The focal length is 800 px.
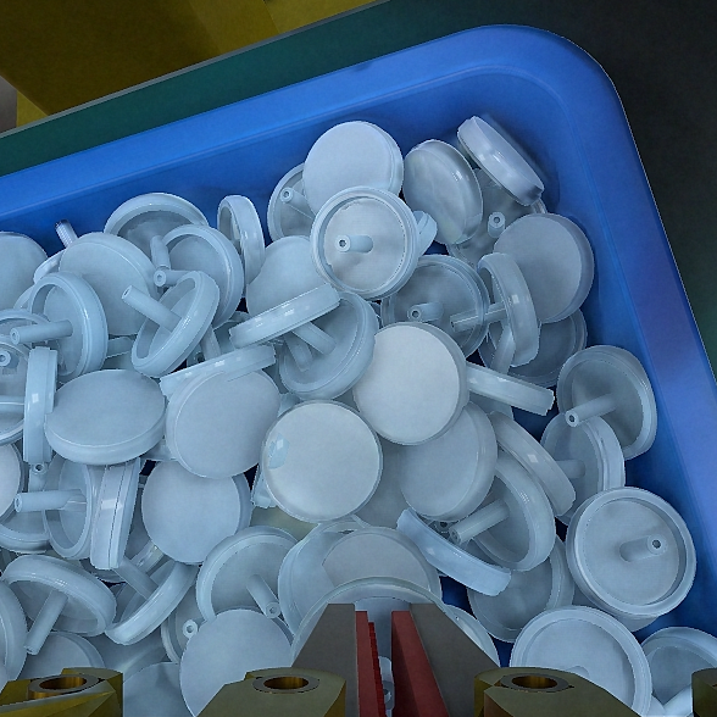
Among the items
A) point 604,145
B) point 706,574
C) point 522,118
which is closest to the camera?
point 706,574

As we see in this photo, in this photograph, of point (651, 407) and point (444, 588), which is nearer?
point (651, 407)

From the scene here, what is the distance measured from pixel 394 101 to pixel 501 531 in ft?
0.417

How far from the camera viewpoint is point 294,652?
0.136 meters

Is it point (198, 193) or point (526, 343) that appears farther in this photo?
point (198, 193)

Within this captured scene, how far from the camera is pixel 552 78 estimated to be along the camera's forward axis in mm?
227

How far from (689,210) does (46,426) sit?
0.195 meters

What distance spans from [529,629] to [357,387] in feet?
0.240

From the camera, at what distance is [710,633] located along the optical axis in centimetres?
20.3

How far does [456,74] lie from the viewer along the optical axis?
0.233 metres

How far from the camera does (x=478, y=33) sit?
23.4 cm

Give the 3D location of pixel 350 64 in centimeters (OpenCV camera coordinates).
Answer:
(-0.3, -10.2, 27.5)

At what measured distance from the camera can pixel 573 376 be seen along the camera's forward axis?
0.751 ft

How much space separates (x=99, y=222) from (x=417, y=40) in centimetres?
12.3

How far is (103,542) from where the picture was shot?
7.85 inches

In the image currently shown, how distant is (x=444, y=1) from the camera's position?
273 millimetres

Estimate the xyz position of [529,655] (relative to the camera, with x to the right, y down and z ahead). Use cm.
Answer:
(4.2, 7.2, 19.6)
